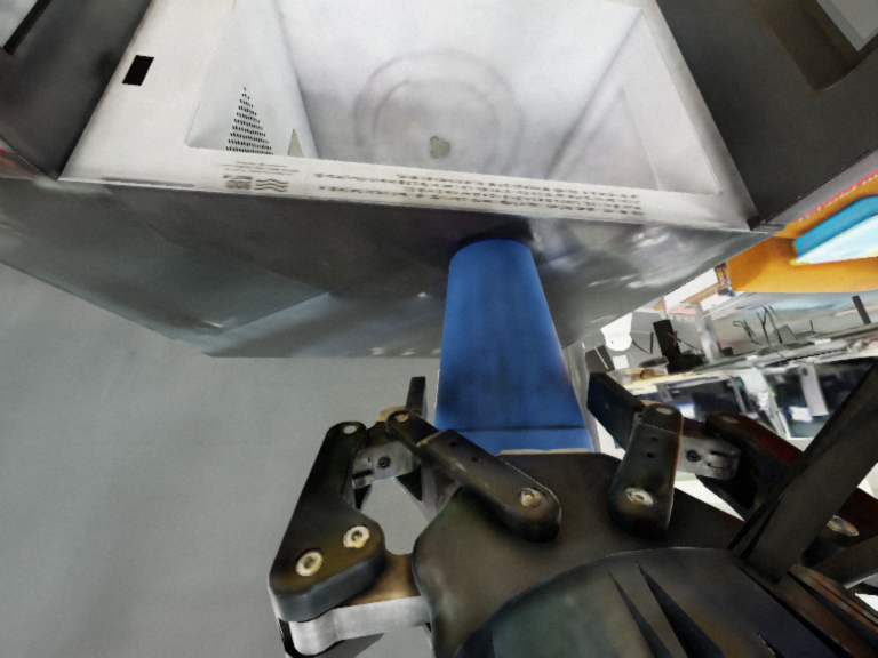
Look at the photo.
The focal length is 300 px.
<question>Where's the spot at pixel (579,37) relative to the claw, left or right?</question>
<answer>To reach the spot at pixel (579,37), the hand has to go right.</answer>
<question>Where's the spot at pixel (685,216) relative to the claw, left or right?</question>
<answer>To reach the spot at pixel (685,216), the hand has to go right.</answer>
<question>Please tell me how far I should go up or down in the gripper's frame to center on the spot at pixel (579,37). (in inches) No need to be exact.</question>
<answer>The up/down offset of the spot at pixel (579,37) from the tool axis, in the gripper's frame, is 10 inches up.</answer>
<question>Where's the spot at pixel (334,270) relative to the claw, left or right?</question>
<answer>To reach the spot at pixel (334,270), the hand has to go left.</answer>
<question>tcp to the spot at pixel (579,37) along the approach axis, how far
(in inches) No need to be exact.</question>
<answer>In the gripper's forward direction, the gap from the tips to the spot at pixel (579,37) measures 7 inches.</answer>
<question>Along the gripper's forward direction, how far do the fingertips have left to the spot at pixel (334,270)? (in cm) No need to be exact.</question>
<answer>To be level with the spot at pixel (334,270), the gripper must still advance 5 centimeters.</answer>
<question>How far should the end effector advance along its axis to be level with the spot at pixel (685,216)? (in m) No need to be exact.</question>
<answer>For the fingertips to be even with the spot at pixel (685,216), the arm must advance 0.03 meters.</answer>
